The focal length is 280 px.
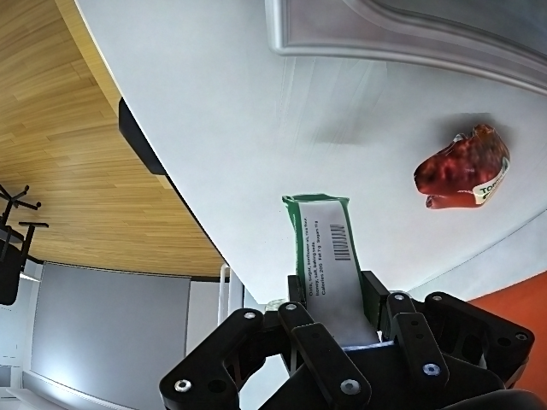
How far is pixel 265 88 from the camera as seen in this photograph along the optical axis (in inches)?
7.02

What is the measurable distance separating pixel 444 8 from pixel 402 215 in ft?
0.908

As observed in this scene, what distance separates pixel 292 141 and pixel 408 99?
9.9 cm

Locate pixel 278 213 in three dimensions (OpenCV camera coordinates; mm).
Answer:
(6, 10, 350)

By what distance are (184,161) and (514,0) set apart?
37.0cm

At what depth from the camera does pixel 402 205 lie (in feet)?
1.078

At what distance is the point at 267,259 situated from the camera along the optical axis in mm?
534

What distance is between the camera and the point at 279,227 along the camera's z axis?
39.2cm

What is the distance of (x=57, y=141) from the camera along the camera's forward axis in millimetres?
1423

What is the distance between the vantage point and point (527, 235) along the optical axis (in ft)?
1.272

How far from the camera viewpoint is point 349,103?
18.8 cm

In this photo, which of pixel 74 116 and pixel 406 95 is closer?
pixel 406 95

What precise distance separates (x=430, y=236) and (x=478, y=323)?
392mm

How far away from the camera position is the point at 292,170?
0.874 feet

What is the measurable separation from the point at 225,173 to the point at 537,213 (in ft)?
1.778

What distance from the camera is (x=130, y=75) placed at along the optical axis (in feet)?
0.528

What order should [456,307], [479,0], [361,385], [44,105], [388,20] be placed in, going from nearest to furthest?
[361,385] < [456,307] < [388,20] < [479,0] < [44,105]

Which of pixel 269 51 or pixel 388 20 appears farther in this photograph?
pixel 269 51

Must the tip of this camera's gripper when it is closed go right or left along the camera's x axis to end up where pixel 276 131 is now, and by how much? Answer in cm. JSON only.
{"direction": "left", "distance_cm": 3.1}

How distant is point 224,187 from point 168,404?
24.6 centimetres

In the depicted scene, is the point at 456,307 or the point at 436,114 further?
the point at 436,114

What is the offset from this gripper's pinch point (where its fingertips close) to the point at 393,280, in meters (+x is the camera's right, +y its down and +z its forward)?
(0.322, 0.174, 0.592)

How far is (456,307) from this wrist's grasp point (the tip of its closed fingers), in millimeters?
81

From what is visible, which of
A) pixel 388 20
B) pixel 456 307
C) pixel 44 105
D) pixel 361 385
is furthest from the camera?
pixel 44 105

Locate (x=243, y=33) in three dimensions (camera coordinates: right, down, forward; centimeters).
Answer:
(-1.8, -9.9, 14.0)

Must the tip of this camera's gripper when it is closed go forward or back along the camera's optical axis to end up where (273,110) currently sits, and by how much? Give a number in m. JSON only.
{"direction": "forward", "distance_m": 0.033}

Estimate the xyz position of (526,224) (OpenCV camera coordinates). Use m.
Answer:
(0.500, 0.038, 0.393)
